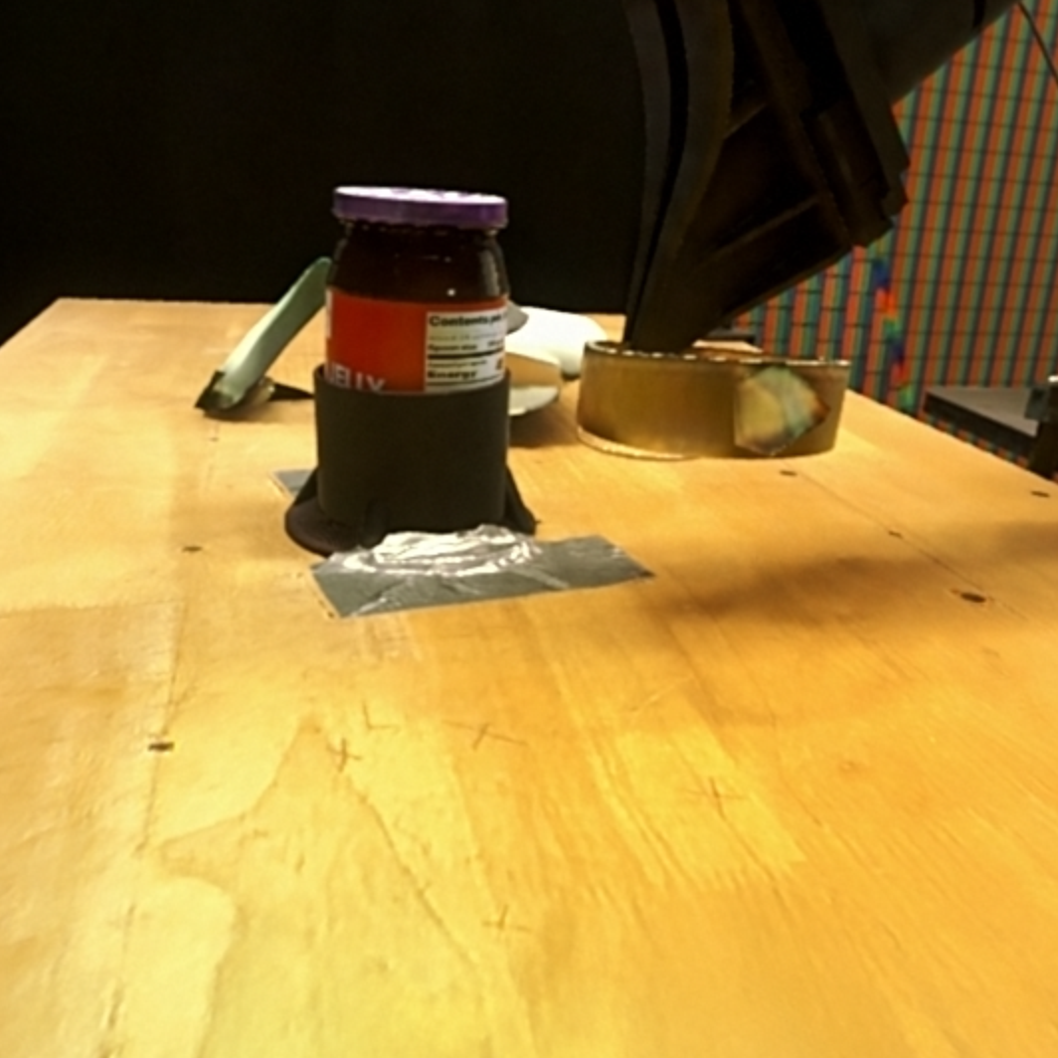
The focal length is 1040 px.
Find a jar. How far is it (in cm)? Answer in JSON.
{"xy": [396, 337], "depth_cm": 38.4}
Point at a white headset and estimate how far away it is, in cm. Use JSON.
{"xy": [299, 305], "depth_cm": 57.8}
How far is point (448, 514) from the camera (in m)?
0.405
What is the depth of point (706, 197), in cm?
33.8
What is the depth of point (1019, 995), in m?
0.210
